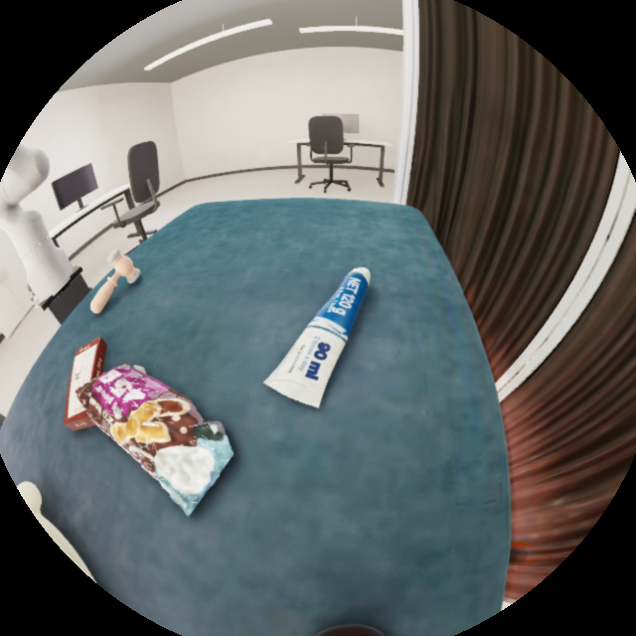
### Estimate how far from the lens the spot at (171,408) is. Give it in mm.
~170 millimeters

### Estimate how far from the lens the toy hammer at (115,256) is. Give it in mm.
~300 millimeters

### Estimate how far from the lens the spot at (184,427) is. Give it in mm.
~163 millimeters

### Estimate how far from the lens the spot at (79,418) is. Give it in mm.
~149 millimeters

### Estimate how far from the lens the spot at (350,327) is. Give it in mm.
~246 millimeters

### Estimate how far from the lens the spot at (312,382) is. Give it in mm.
~208 millimeters

